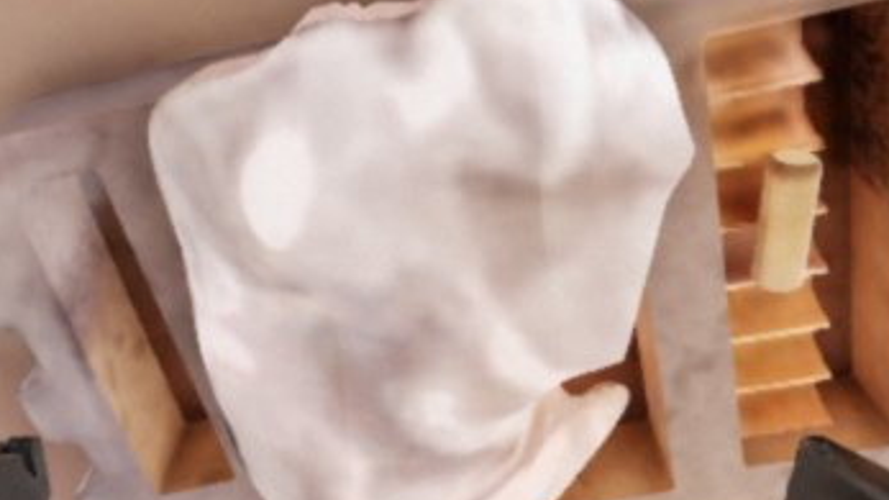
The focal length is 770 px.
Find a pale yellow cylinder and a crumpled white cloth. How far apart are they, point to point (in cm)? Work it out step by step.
Pale yellow cylinder: pixel (769, 273), depth: about 14.3 cm
Crumpled white cloth: pixel (452, 221), depth: about 10.6 cm
Gap in the image plane: about 6.1 cm
Depth gap = 14.3 - 10.6 = 3.7 cm
Straight-line distance = sqrt(gap in the image plane^2 + depth gap^2) = sqrt(6.1^2 + 3.7^2) = 7.1 cm
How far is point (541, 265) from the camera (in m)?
0.11
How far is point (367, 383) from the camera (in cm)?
12.0
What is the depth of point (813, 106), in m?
0.15
